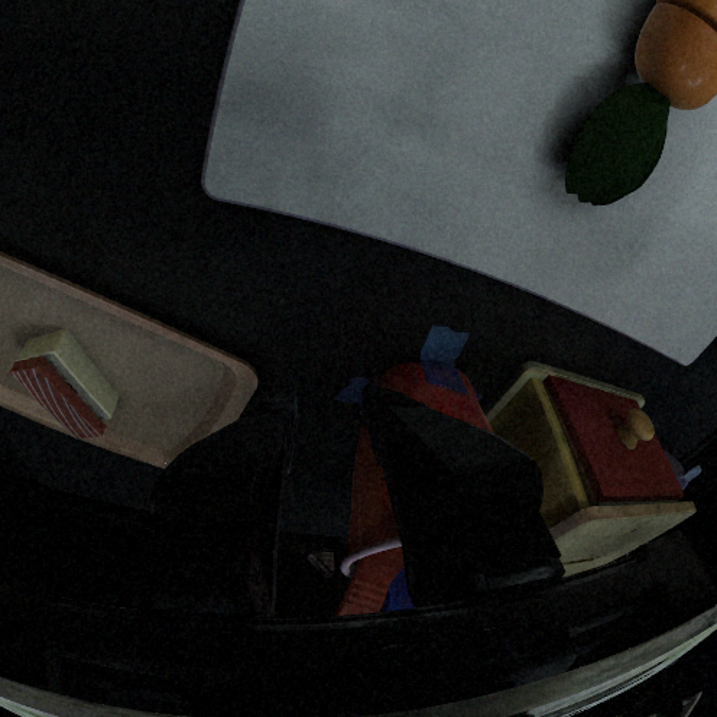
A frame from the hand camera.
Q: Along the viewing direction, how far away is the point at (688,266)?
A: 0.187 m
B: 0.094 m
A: A
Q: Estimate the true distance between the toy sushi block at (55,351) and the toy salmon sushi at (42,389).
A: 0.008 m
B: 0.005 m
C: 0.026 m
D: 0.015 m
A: C
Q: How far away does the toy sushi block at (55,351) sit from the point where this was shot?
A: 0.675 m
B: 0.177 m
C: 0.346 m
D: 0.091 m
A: B
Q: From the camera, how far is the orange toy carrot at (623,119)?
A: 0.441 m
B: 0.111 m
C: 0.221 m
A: B
